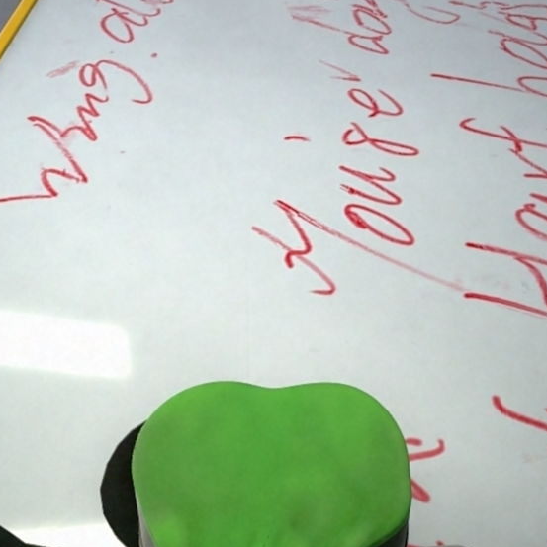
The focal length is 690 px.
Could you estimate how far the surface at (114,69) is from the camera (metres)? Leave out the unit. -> 0.270
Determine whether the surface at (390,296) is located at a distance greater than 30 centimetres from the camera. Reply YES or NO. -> NO
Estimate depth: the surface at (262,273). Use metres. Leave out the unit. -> 0.198
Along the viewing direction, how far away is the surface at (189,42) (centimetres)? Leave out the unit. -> 28.3
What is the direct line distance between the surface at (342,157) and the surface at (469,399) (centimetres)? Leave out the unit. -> 9.6
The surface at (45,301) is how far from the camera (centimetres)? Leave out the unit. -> 19.3
